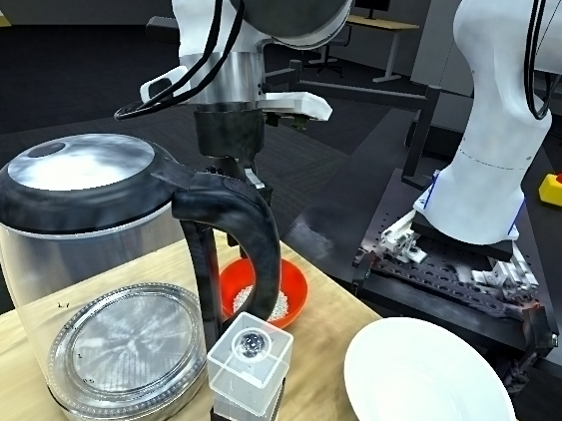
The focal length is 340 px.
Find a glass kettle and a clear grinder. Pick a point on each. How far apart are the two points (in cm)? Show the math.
Glass kettle: at (143, 293), depth ≈ 24.2 cm
Clear grinder: at (262, 364), depth ≈ 22.0 cm
Offset across the image ≈ 9.4 cm
Depth offset = 24.2 - 22.0 = 2.2 cm
Straight-line distance = √(offset across the image² + depth offset²) = √(9.4² + 2.2²) = 9.7 cm
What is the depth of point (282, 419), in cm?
33.8
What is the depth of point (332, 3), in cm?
23.9
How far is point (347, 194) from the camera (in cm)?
87.5
